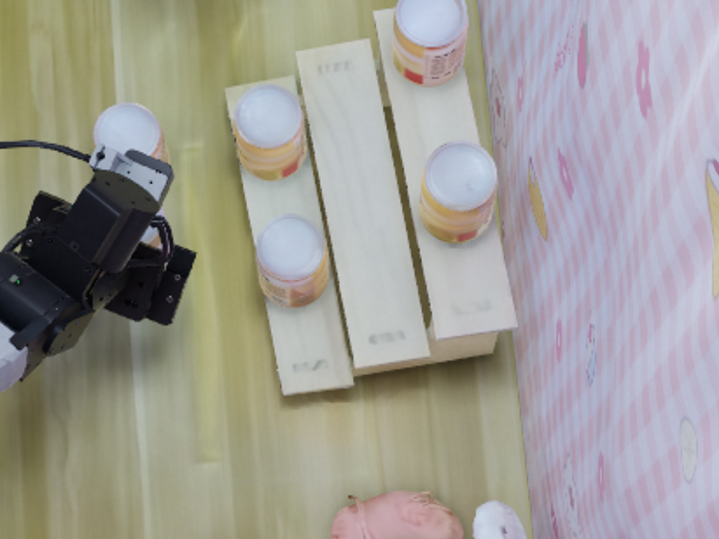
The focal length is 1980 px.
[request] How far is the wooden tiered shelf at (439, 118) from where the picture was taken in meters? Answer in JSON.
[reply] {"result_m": 1.74}
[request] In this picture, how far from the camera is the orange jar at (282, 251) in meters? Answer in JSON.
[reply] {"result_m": 1.73}
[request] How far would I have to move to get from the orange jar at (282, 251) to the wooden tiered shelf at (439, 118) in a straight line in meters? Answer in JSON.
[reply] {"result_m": 0.18}
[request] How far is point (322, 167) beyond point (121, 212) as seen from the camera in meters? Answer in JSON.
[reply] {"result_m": 0.28}
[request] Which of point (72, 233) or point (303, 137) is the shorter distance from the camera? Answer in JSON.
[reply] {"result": "point (72, 233)"}
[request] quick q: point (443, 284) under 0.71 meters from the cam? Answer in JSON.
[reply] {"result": false}
